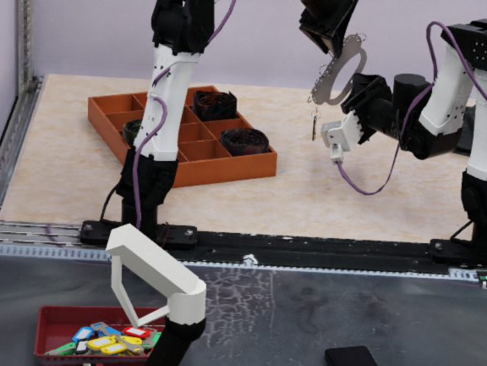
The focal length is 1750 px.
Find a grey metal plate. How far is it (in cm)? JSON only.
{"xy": [324, 91], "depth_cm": 326.9}
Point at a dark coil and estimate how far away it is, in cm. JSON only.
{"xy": [217, 109], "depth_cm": 341.2}
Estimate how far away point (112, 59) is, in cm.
375.5
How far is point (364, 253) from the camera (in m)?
3.06
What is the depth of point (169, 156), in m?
2.98
